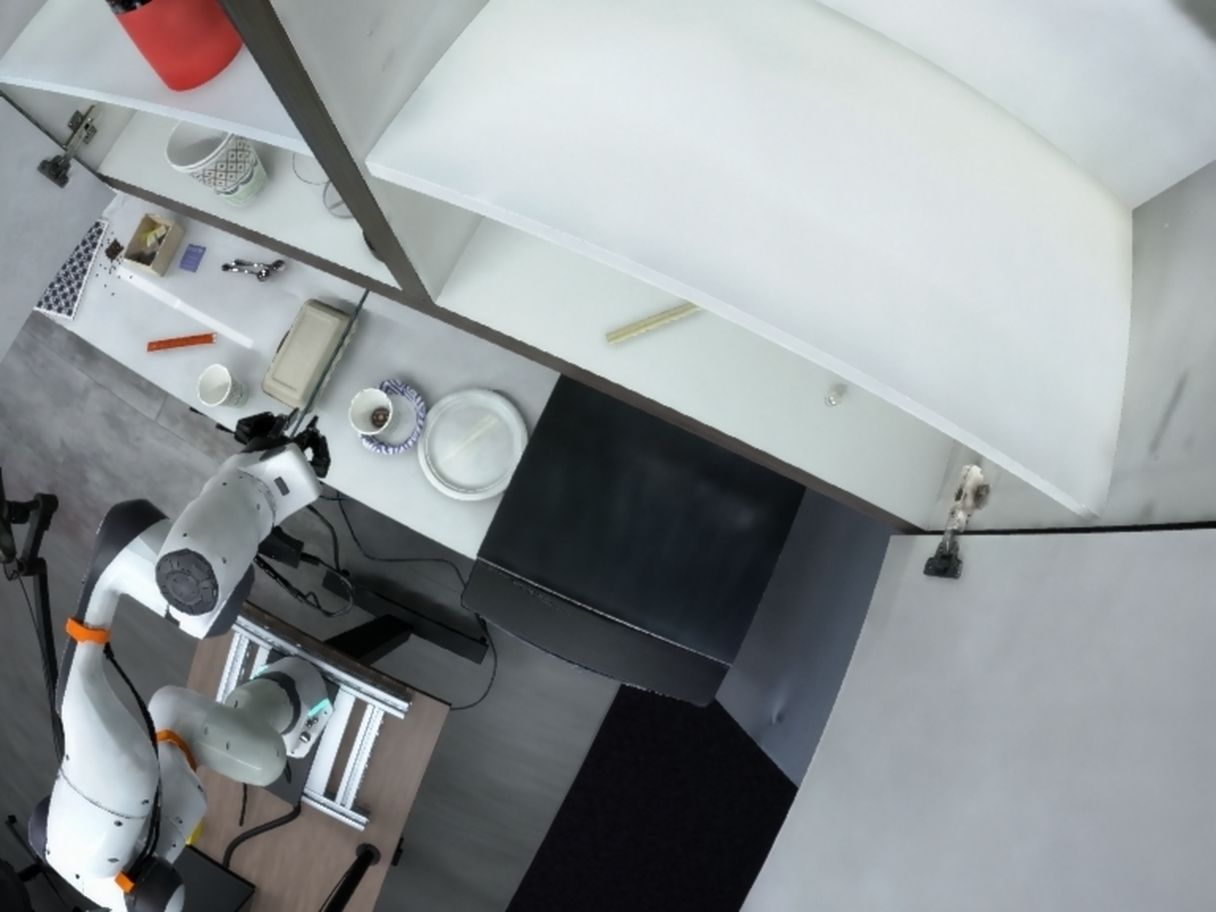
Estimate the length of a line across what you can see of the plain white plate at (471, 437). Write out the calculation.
Real size ≈ 22.8 cm
Edges: (446, 495), (493, 392)
Size in pixels = √((493 − 446)² + (495 − 392)²) = 113 px
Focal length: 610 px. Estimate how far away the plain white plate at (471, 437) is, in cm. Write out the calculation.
Distance from the camera = focal length × real size / size in pixels = 610 × 22.8 / 113 = 123.1 cm
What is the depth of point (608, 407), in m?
0.794
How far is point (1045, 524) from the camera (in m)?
0.402
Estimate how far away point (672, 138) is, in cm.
34.5
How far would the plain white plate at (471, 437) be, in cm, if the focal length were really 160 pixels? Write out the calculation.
Distance from the camera = focal length × real size / size in pixels = 160 × 22.8 / 113 = 32.3 cm
